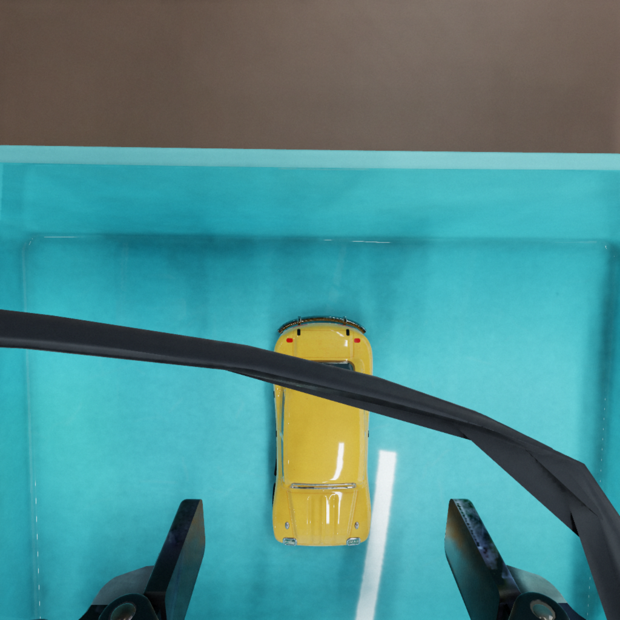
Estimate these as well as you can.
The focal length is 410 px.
Input: Please tell me the depth of the spot at pixel (100, 594) as seen from the camera.
Output: 10.5 cm
Input: How distant is the spot at pixel (587, 240) from the spot at pixel (542, 318)?
Output: 4.4 cm
Input: How far do you reckon the spot at pixel (376, 529) is from the spot at pixel (100, 594)?
Output: 14.8 cm
Input: So how far is the spot at pixel (147, 25) from the spot at pixel (264, 8)?
Output: 5.8 cm
Input: Camera distance of the spot at pixel (147, 25)?
Output: 20.1 cm
Input: Camera-to-spot at pixel (587, 240) range?
Output: 20.4 cm
Input: How far away from the viewer does the spot at pixel (264, 8) sit?
Output: 20.1 cm
